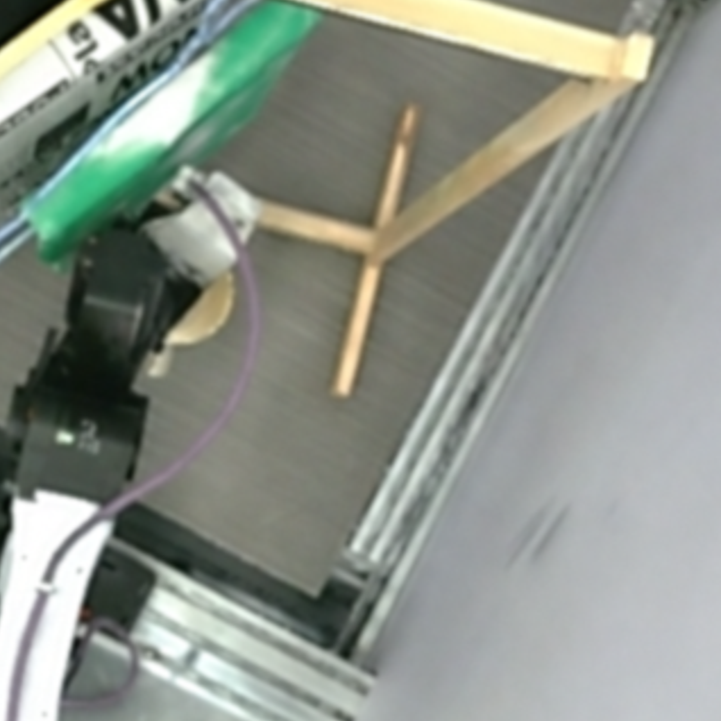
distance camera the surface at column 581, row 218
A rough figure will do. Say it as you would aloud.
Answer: five feet
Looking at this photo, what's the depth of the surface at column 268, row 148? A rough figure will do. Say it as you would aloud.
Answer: five feet
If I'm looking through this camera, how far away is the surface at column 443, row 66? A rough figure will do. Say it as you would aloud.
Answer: five feet
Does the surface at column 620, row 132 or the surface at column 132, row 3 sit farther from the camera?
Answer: the surface at column 620, row 132
